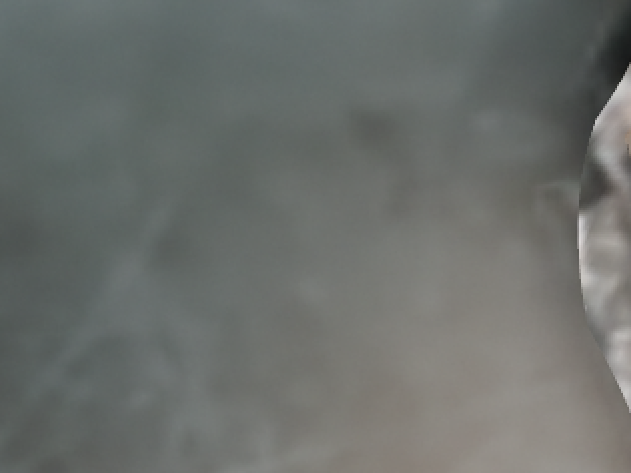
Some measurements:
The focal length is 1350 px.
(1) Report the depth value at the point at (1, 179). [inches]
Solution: Roughly 6.4 inches.
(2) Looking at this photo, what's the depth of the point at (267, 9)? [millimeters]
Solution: Roughly 152 millimeters.
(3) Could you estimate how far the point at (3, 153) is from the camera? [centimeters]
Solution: Roughly 16.1 centimeters.
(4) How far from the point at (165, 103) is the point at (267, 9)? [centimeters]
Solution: Roughly 1.7 centimeters.
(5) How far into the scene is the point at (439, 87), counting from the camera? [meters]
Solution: Roughly 0.159 meters.
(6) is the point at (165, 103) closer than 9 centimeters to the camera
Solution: No.
